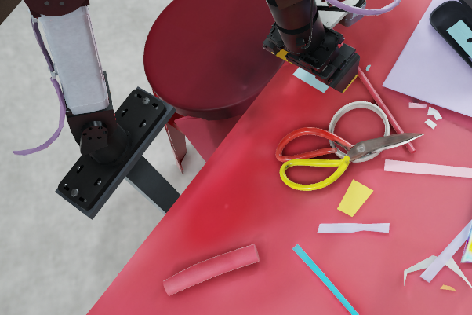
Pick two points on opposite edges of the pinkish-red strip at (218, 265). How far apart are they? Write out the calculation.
True size: about 13.6 cm
Edge pixels: (163, 286), (257, 251)
Size in pixels = sqrt((257 - 163)^2 + (286 - 251)^2) = 100 px
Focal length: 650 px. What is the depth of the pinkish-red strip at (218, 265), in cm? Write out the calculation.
Distance = focal length * true size / size in pixels = 650 * 13.6 / 100 = 88.4 cm
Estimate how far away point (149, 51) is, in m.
1.40
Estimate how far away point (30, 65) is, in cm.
218.2
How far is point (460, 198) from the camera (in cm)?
82.2
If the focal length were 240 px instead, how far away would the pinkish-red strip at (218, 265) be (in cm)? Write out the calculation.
Distance = focal length * true size / size in pixels = 240 * 13.6 / 100 = 32.6 cm
